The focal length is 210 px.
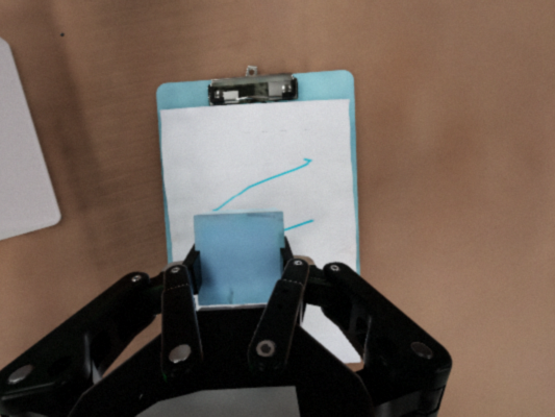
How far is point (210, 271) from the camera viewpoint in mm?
135

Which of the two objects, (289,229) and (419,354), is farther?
(289,229)

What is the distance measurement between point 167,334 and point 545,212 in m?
0.391

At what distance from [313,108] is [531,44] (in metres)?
0.247

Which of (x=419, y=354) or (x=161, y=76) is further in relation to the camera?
(x=161, y=76)

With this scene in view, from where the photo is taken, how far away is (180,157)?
22.3 centimetres

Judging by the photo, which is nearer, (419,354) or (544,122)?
(419,354)

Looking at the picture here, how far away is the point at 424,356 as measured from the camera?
68 mm

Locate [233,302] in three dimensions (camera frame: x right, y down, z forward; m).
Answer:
(-0.030, 0.062, 0.137)

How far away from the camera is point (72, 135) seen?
0.742 feet

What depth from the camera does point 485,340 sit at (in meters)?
0.269

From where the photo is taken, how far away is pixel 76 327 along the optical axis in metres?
0.072

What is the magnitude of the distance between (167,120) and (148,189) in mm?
82

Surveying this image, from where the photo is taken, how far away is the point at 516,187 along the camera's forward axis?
0.865 feet

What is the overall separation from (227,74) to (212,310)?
0.821ft

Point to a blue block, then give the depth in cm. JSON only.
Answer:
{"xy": [256, 247], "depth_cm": 13.7}

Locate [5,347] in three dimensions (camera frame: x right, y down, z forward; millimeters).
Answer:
(-344, 175, 231)

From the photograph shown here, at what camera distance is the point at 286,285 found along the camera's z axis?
0.093 metres
